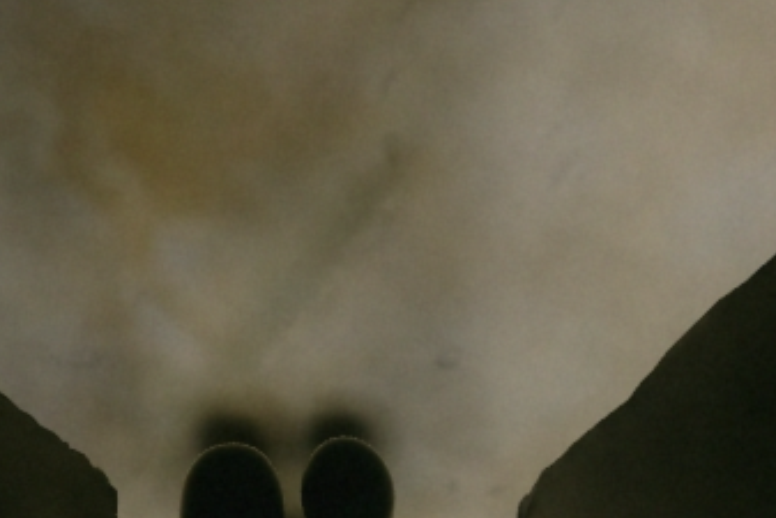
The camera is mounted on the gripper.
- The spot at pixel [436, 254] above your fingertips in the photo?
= yes
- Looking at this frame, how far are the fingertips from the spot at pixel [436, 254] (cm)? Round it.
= 3
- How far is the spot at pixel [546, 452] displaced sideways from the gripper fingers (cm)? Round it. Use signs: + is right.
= 3
